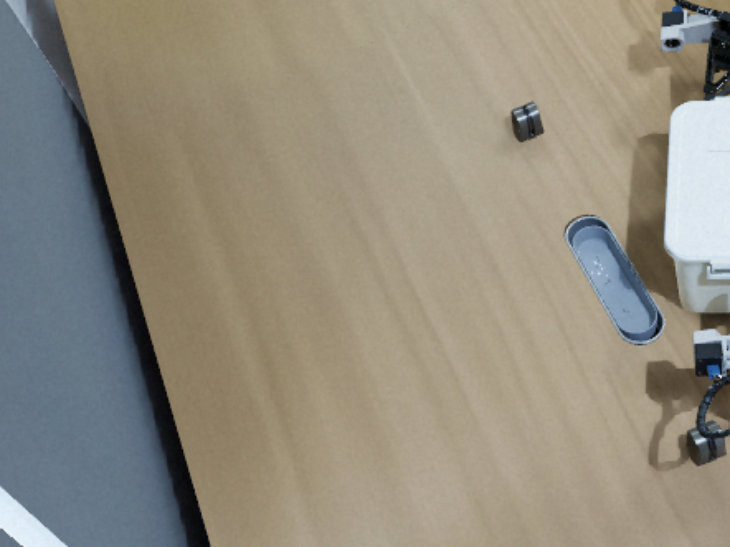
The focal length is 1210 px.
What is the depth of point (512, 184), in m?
1.750
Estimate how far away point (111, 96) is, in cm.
204.9
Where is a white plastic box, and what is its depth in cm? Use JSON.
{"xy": [692, 281], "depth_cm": 150.0}
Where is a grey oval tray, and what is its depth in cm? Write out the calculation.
Pixel: (597, 261)
Endpoints: (594, 292), (635, 268)
Apparent span = √((635 − 594)² + (292 − 268)²) = 48 px
Real span ≈ 6.6 cm
Depth = focal length × real span / apparent span = 1210 × 6.6 / 48 = 166.4 cm
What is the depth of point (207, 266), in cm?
180.9
